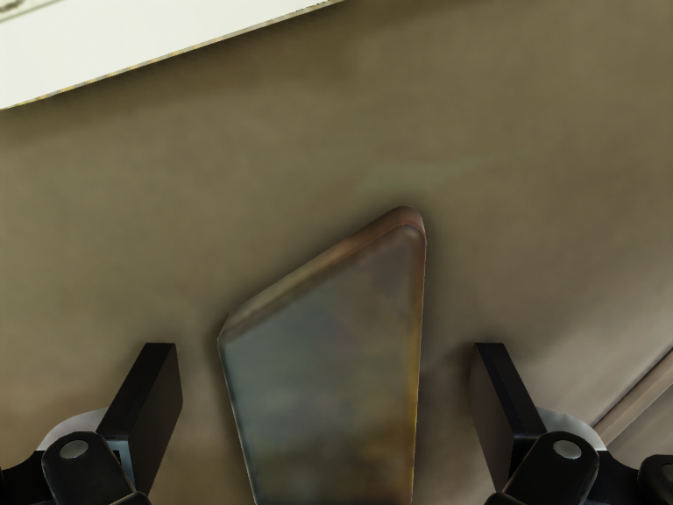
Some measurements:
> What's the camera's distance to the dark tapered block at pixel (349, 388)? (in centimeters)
15.0 cm, roughly.
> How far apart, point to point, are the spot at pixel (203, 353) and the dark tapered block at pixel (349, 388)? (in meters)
Around 0.045 m.
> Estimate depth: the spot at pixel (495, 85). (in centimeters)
That's 13.1 cm.
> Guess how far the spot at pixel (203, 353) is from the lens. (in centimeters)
Somewhere near 16.6 cm.
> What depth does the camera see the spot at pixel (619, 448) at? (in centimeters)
Somewhere near 17.8 cm.
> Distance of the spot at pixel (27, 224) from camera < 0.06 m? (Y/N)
N
